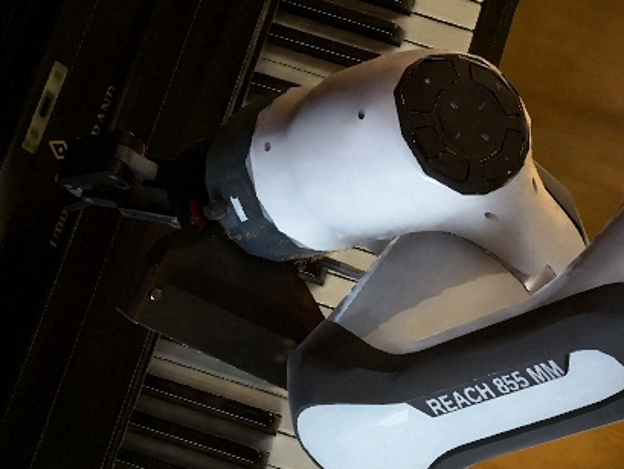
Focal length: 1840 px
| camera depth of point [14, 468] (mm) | 1093 |
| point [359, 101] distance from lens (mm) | 864 |
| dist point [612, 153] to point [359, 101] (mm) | 1338 |
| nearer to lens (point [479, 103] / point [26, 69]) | point [479, 103] |
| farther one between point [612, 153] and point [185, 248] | point [612, 153] |
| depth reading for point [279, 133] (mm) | 926 |
